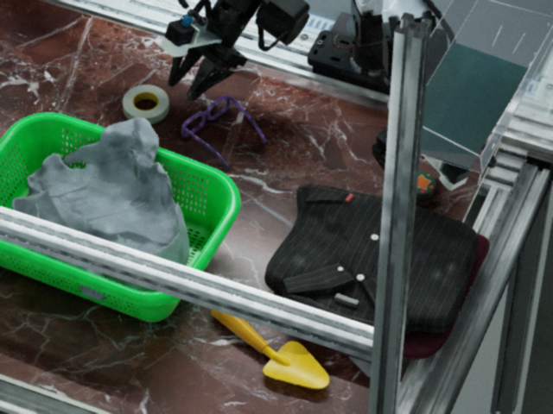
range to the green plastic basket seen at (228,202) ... 3.07 meters.
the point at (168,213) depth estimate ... 3.10 meters.
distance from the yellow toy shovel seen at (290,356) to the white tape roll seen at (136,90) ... 0.56 meters.
